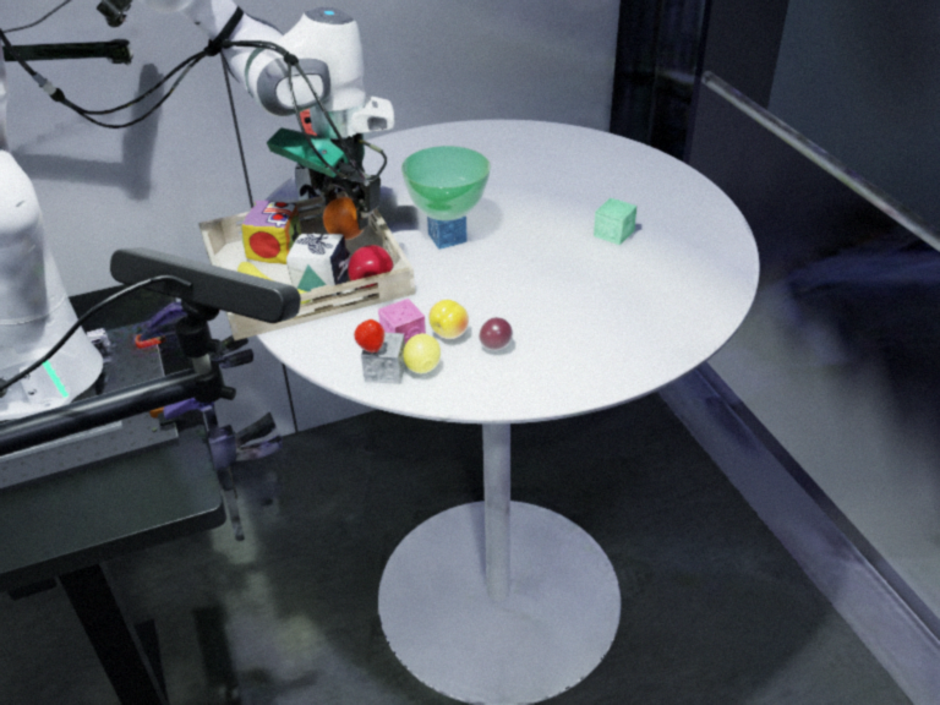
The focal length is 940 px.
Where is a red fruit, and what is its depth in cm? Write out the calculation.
Pixel: (358, 268)
Endpoints: (349, 265), (389, 255)
Apparent size = sqrt((389 - 349)^2 + (265 - 255)^2) = 41 px
Actual size ≈ 6.7 cm
Depth = focal length * actual size / apparent size = 940 * 6.7 / 41 = 153.6 cm
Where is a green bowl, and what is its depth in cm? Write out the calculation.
Pixel: (457, 187)
Endpoints: (405, 182), (486, 182)
Apparent size = 486 - 405 = 81 px
Actual size ≈ 13.6 cm
Depth = focal length * actual size / apparent size = 940 * 13.6 / 81 = 157.8 cm
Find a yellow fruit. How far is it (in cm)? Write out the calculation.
Pixel: (452, 326)
Endpoints: (431, 307), (465, 330)
Apparent size = sqrt((465 - 431)^2 + (330 - 307)^2) = 41 px
Actual size ≈ 6.4 cm
Depth = focal length * actual size / apparent size = 940 * 6.4 / 41 = 146.7 cm
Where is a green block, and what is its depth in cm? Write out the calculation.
Pixel: (612, 229)
Endpoints: (608, 240), (621, 200)
Apparent size = sqrt((621 - 608)^2 + (240 - 200)^2) = 42 px
Actual size ≈ 7.5 cm
Depth = focal length * actual size / apparent size = 940 * 7.5 / 42 = 167.9 cm
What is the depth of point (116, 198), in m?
2.158
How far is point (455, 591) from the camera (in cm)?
234.5
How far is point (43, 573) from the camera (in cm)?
125.3
